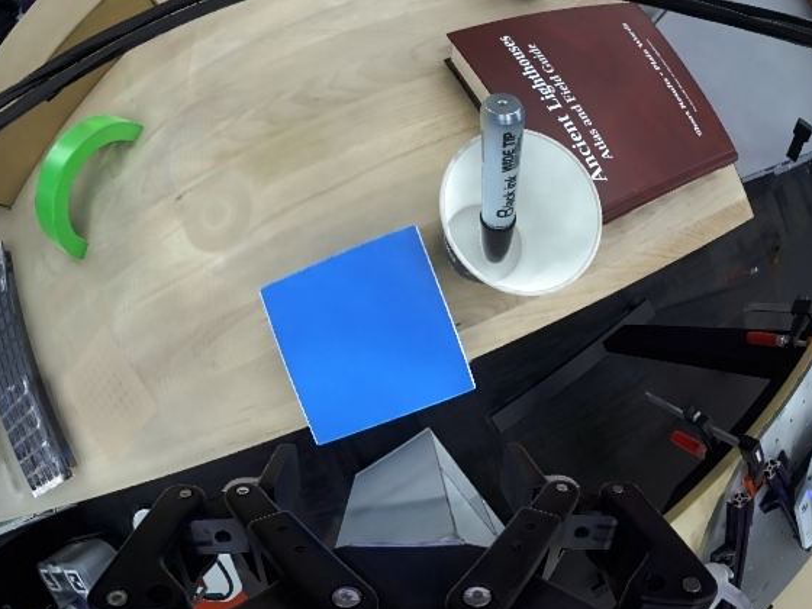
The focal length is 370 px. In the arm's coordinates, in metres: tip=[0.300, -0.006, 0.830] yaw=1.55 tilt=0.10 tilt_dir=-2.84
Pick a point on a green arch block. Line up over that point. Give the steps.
Green arch block: pixel (57, 174)
Going straight down, the gripper lands at: (400, 340)
Offset right in the picture ≈ -0.296 m
Offset up in the picture ≈ 0.186 m
Picture right, in the arm's axes = (cos(yaw), sin(yaw)) = (cos(1.55), sin(1.55)) = (0.021, 1.000)
Picture up, in the arm's axes = (-sin(yaw), cos(yaw)) = (-1.000, 0.021)
Move = offset right · picture right + offset up · picture up = -0.296 · (0.021, 1.000) + 0.186 · (-1.000, 0.021) = (-0.192, -0.292) m
Goal = tip + move = (0.300, -0.006) + (-0.192, -0.292) = (0.108, -0.298) m
Distance to move = √((-0.192)² + (-0.292)²) = 0.349 m
Lined up already (within 0.02 m)? 0.349 ≥ 0.02, so no
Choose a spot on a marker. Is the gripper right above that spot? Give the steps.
Marker: pixel (495, 200)
Going straight down, the gripper lands at: (400, 340)
Offset right in the picture ≈ 0.053 m
Offset up in the picture ≈ 0.125 m
Picture right, in the arm's axes = (cos(yaw), sin(yaw)) = (cos(1.55), sin(1.55)) = (0.021, 1.000)
Picture up, in the arm's axes = (-sin(yaw), cos(yaw)) = (-1.000, 0.021)
Move = offset right · picture right + offset up · picture up = 0.053 · (0.021, 1.000) + 0.125 · (-1.000, 0.021) = (-0.124, 0.056) m
Goal = tip + move = (0.300, -0.006) + (-0.124, 0.056) = (0.176, 0.050) m
Distance to move = √((-0.124)² + 0.056²) = 0.136 m
Lined up (within 0.02 m)? 0.136 ≥ 0.02, so no
